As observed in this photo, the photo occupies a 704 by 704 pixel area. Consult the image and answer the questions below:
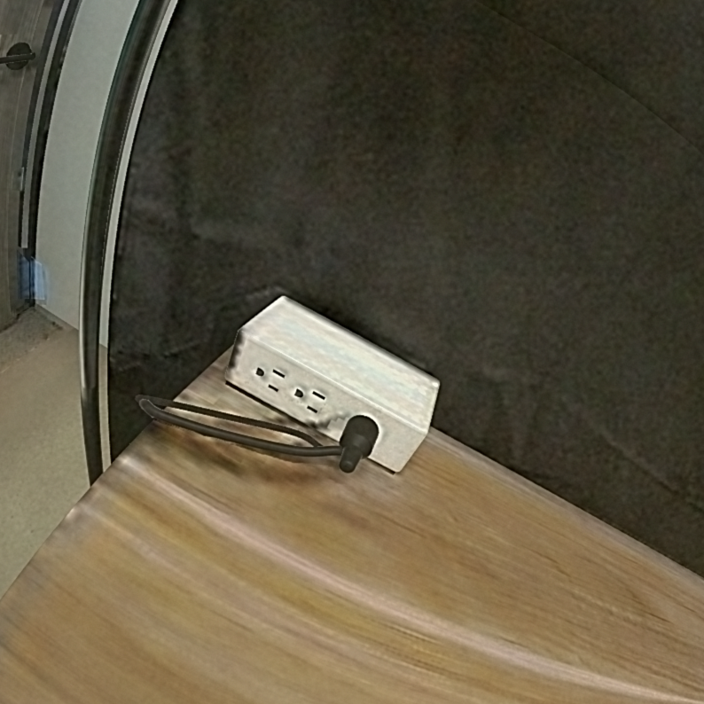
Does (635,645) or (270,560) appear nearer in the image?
(270,560)

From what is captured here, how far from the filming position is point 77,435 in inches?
44.98

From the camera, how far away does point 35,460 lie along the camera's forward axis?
3.338 ft

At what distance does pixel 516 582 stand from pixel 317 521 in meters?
0.146

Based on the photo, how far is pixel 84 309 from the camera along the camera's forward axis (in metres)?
0.354

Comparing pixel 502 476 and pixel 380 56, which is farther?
pixel 502 476

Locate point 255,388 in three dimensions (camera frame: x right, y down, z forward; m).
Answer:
(-0.066, 0.024, 0.297)

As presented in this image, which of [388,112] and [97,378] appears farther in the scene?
[97,378]

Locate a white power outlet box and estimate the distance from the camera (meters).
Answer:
(316, 375), 0.278 meters

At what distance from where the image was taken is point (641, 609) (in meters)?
0.273

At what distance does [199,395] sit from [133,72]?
23.7cm

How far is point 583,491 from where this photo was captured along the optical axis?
342 mm

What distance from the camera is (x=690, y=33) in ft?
0.558

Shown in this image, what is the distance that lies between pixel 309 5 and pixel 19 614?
364 millimetres

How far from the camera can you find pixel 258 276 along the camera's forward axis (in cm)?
35.0

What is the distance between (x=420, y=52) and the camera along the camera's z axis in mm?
227

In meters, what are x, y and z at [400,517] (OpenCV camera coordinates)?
(0.030, 0.106, 0.270)

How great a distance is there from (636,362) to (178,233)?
35.7 centimetres
